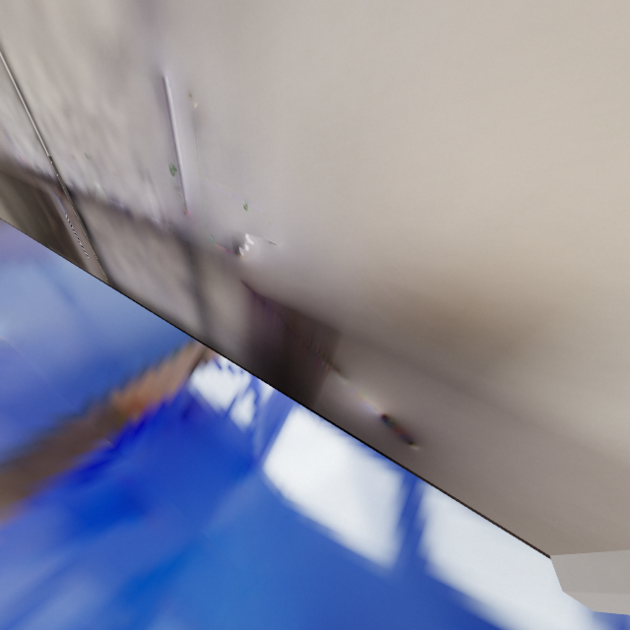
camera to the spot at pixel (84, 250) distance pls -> 1.51 m
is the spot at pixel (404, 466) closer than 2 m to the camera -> Yep
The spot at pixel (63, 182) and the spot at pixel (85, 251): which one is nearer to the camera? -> The spot at pixel (63, 182)
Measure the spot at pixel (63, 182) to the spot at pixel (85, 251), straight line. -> 0.54 m
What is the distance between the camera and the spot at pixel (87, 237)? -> 1.39 m
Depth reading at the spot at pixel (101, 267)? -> 1.51 m
